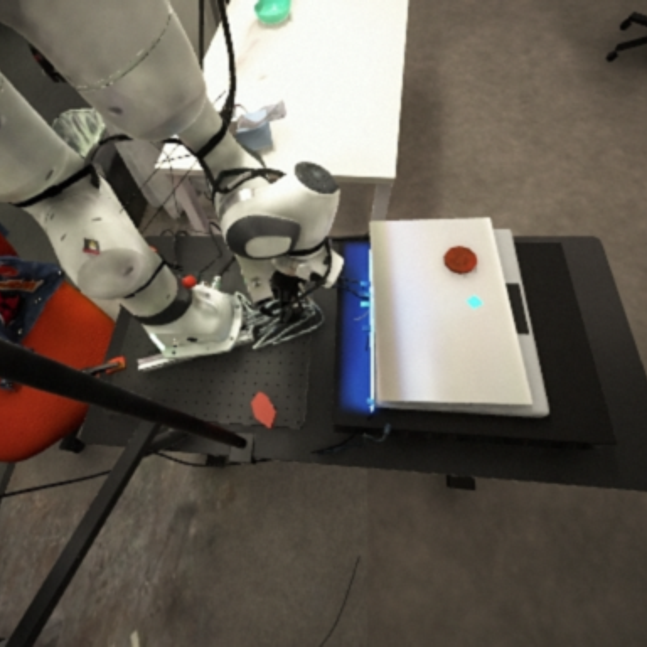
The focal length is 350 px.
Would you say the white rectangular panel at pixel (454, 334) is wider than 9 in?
yes
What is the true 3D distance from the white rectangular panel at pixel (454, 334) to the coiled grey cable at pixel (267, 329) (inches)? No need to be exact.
16 in
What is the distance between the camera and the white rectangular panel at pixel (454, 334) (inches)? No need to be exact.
26 in
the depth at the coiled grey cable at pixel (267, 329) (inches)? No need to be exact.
32 in
